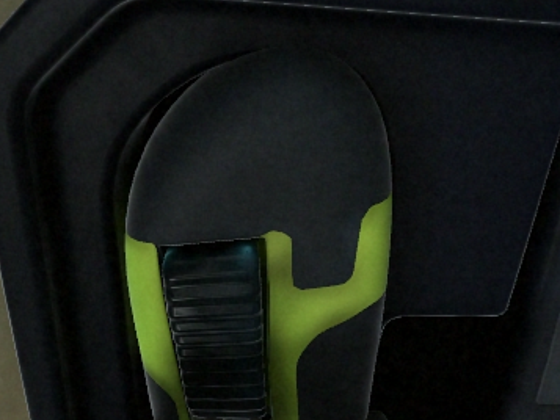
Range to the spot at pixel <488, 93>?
0.077 metres
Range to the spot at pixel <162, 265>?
0.083 metres
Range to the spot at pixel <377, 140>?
0.076 metres
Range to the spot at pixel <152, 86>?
0.079 metres
